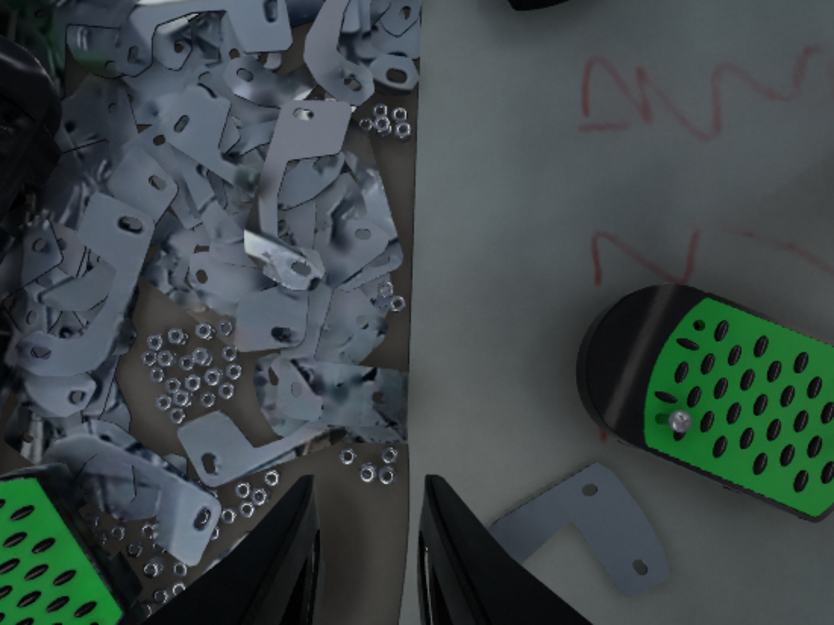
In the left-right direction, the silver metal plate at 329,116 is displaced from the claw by 1.7 centimetres to the left.
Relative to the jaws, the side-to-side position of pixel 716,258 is 14.9 centimetres to the right.
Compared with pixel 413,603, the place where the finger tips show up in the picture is higher.
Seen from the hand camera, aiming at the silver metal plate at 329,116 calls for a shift up.
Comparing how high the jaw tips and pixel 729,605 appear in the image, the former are higher.
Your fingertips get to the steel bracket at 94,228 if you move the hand 12.1 centimetres to the left, 4.4 centimetres up and 11.8 centimetres forward.
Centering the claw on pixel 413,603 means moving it 1.8 centimetres to the right and 9.8 centimetres down.
